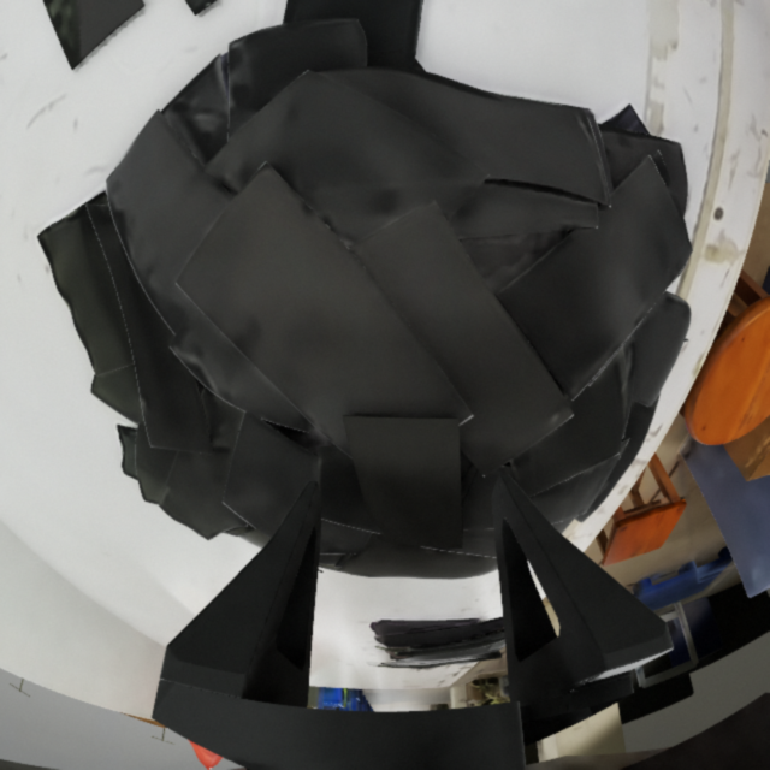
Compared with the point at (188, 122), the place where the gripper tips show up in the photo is lower.
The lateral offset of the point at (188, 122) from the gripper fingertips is 3 inches left.
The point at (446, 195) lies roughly 4 inches from the fingertips.
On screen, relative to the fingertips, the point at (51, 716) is lower.
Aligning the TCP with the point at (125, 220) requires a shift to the left.
